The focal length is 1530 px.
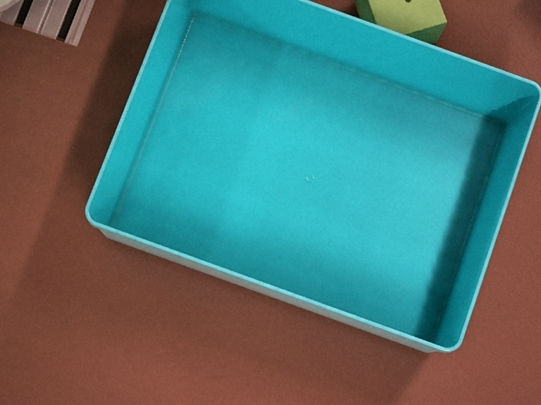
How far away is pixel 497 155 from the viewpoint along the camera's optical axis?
136.7 cm

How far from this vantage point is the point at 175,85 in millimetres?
1373

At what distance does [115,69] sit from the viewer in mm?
1377

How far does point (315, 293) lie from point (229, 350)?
0.090m

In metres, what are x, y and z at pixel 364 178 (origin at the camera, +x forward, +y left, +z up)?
(1.364, -0.084, 0.021)

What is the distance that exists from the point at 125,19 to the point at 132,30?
0.013 metres

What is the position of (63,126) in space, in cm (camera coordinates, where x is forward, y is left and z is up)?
(136.4, 18.3, 6.7)

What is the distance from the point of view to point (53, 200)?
1.350 meters

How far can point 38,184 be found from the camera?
135.3 cm

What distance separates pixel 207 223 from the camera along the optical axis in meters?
1.349

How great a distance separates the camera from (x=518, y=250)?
4.466 ft

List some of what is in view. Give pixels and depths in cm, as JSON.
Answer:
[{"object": "turquoise bin", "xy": [287, 163], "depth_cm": 136.4}]

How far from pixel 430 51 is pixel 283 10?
132 millimetres

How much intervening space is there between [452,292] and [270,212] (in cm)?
17.5

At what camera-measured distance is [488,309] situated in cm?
134.9
